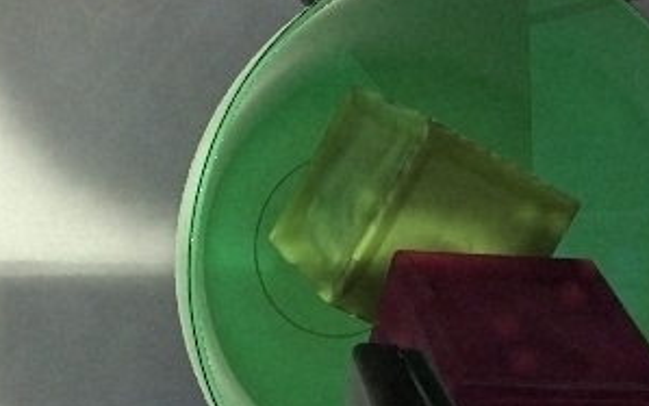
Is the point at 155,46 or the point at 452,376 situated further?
the point at 155,46

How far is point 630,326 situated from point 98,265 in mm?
146

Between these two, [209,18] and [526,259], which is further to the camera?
[209,18]

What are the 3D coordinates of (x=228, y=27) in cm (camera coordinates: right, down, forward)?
(-2.9, -5.4, 31.8)

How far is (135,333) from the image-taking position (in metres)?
0.307

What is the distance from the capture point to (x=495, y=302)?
10.15 inches

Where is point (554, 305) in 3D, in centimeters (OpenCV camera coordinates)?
(5.6, 2.5, 26.3)

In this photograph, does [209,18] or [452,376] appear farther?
[209,18]

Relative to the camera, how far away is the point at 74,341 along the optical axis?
29.9cm

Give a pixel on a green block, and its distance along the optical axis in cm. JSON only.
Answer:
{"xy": [402, 194], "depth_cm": 27.0}

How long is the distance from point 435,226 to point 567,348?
0.049m

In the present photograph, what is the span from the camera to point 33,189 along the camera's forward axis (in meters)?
0.293

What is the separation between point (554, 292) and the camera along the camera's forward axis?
0.884ft

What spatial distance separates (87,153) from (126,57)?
0.031 m

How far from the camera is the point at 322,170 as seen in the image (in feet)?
1.022

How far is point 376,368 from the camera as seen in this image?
0.155 meters

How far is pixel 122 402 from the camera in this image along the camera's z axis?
1.002ft

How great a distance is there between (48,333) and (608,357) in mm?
153
